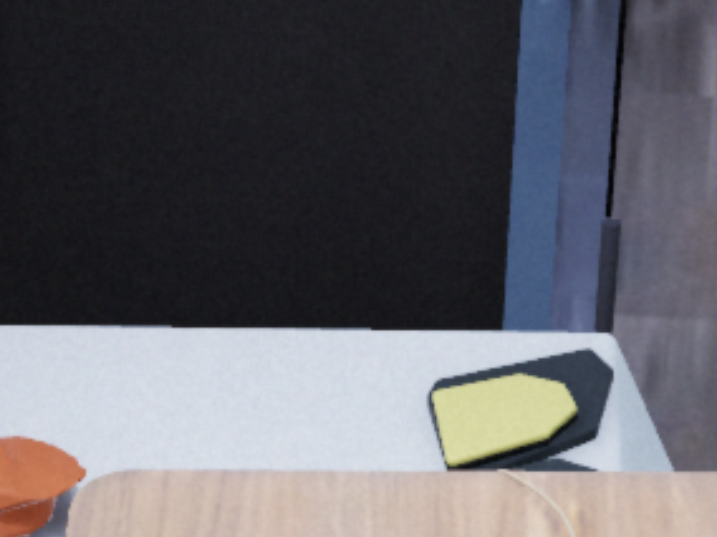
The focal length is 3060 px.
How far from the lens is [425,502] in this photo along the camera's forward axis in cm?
145.1

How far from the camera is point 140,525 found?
143.6 centimetres

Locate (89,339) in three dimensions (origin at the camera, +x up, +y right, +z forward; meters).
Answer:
(-0.061, -0.230, 2.640)

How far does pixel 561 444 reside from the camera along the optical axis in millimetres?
2487

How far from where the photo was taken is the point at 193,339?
264.0 cm

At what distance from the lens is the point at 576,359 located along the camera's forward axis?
8.492 feet

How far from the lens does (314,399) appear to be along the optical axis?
2.561 metres

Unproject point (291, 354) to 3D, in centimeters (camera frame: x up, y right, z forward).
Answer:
(-7.3, -5.7, 262.0)

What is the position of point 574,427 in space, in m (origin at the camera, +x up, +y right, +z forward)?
(-0.130, 0.177, 2.501)

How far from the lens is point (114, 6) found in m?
2.669

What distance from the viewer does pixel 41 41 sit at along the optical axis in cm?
268.3

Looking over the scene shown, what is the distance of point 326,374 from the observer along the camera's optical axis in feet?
8.509

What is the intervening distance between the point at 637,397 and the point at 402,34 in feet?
1.246
